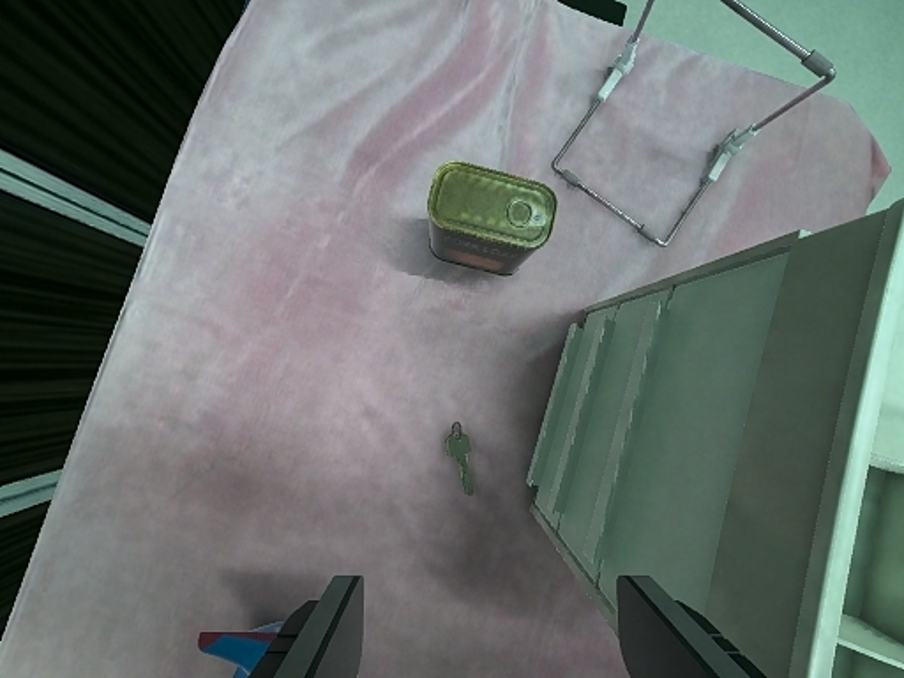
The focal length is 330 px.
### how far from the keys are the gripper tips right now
Roughly 22.6 centimeters

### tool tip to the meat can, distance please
Roughly 23.2 centimeters

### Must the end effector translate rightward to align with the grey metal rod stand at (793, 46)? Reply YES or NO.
YES

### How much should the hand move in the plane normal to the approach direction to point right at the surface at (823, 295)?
12.8 centimeters right, 9.0 centimeters up

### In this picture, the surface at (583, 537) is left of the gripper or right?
Right

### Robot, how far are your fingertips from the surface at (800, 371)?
Roughly 13.7 centimeters

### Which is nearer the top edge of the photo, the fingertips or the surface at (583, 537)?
The surface at (583, 537)

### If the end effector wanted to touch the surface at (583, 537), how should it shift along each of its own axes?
8.0 centimeters right, 5.1 centimeters down, 14.8 centimeters forward

